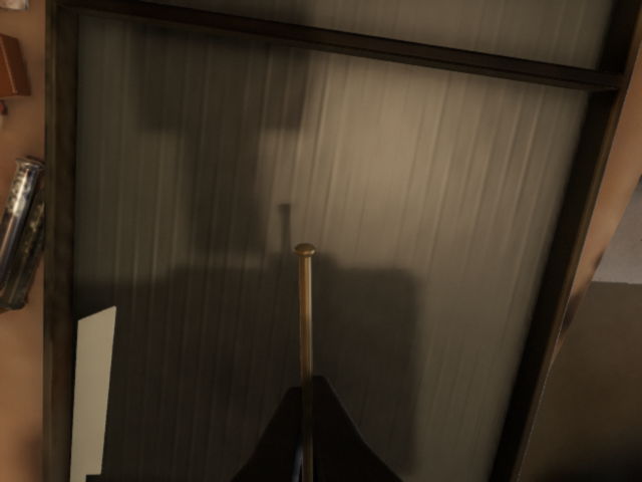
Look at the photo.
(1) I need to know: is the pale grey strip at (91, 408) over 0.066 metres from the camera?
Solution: yes
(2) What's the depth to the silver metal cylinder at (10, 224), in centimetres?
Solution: 13.7 centimetres
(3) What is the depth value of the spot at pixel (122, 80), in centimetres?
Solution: 13.4 centimetres
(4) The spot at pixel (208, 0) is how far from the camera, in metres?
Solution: 0.130 metres
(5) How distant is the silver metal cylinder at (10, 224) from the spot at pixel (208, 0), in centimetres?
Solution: 8.4 centimetres
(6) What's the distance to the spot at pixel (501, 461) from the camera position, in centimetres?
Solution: 16.1 centimetres
